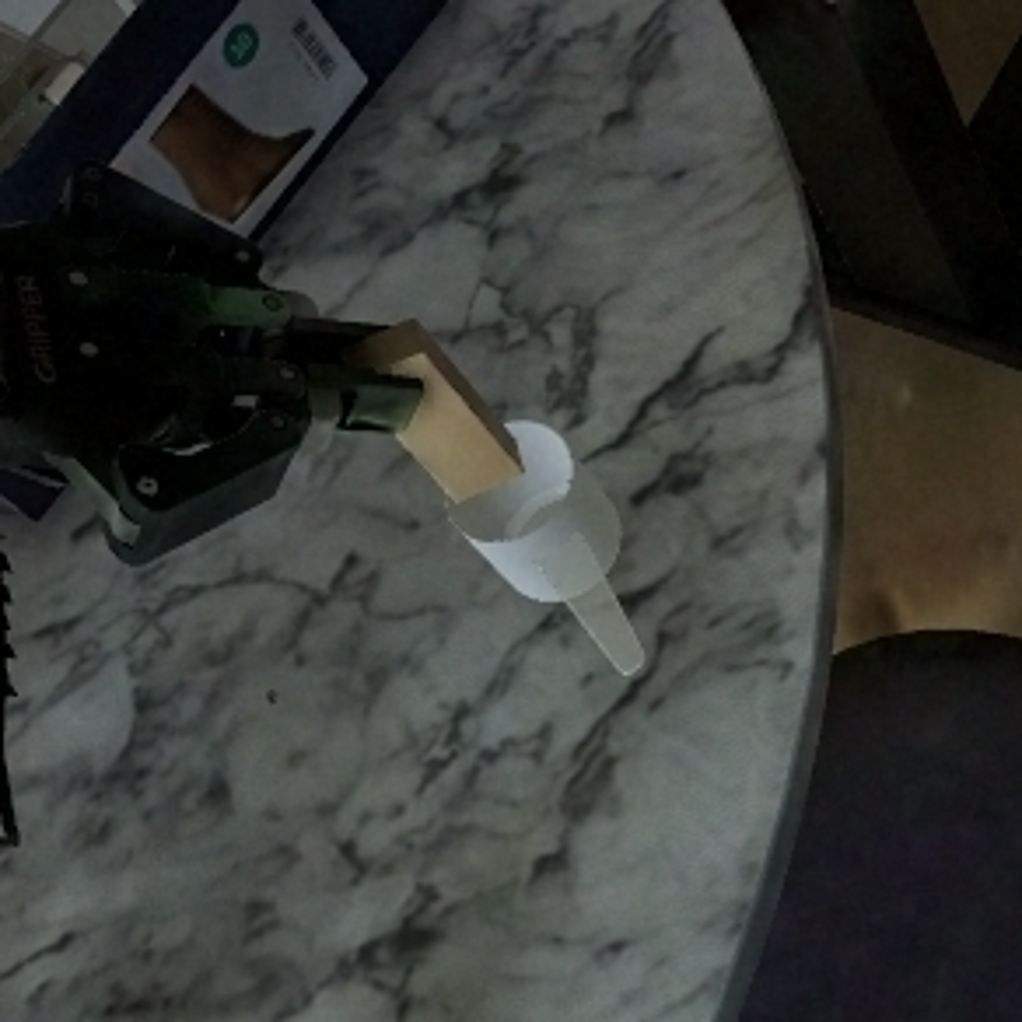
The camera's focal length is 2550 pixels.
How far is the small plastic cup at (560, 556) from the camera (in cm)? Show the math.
Actual size ≈ 4.3 cm
Opposite edges: (523, 594), (611, 506)
Size in the image = √((611 - 523)² + (594 - 506)²) = 124 px
Depth = focal length × actual size / size in the image = 2550 × 4.3 / 124 = 88.4 cm
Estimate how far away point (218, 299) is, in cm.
73.7
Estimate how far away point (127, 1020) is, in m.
0.847
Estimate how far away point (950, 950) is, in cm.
108.7
